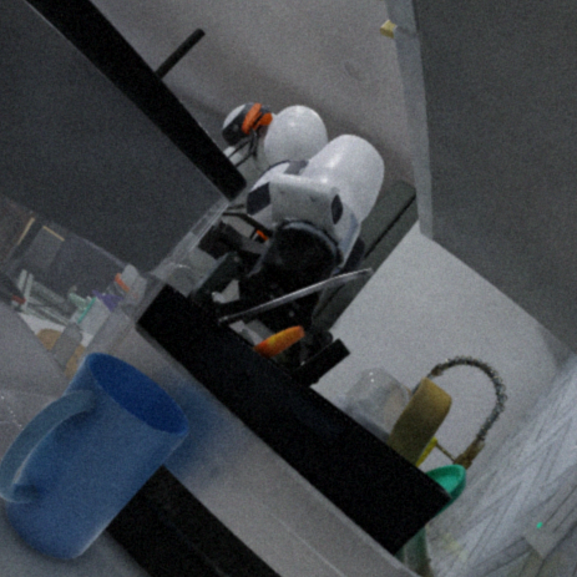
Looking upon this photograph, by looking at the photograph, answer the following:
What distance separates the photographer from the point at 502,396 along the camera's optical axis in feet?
2.912

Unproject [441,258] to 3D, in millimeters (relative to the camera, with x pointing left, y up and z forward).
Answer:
(-468, 102, 1398)

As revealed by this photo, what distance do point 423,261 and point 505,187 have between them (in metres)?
1.150

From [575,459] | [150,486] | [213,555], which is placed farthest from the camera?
[575,459]

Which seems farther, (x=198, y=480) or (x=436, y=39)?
(x=198, y=480)

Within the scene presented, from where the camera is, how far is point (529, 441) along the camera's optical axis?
89.6 cm

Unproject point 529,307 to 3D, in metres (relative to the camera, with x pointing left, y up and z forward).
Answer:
(-0.236, -0.011, 0.423)

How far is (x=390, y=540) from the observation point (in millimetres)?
275

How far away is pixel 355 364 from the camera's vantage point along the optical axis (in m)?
1.390

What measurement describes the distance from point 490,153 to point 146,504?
0.369 meters

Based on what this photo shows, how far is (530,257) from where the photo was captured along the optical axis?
13.49 inches

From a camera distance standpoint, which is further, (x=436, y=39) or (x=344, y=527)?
(x=344, y=527)

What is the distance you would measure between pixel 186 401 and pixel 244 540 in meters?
0.106

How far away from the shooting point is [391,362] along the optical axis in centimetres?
136.4

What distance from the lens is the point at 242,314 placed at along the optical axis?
1.229 feet

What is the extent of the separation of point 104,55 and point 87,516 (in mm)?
239

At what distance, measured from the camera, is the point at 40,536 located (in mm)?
222
